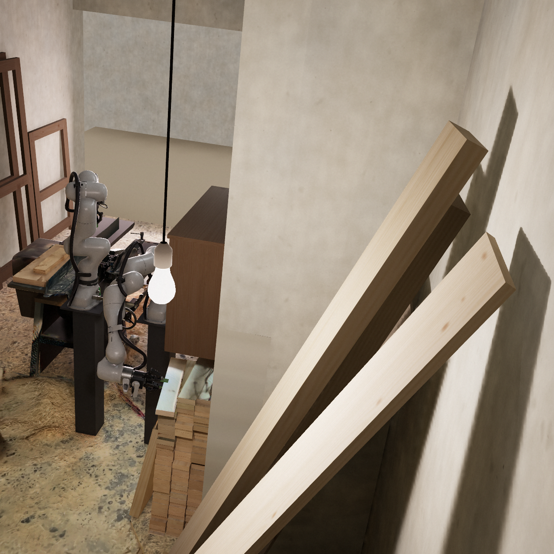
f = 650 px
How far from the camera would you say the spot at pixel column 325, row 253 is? around 2.58 metres
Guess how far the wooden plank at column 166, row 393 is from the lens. around 3.20 metres
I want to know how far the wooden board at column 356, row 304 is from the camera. around 1.59 metres
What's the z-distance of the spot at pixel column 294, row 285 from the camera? around 2.65 metres
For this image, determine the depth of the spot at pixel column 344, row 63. around 2.28 metres
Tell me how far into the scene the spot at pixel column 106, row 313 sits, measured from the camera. around 3.31 metres
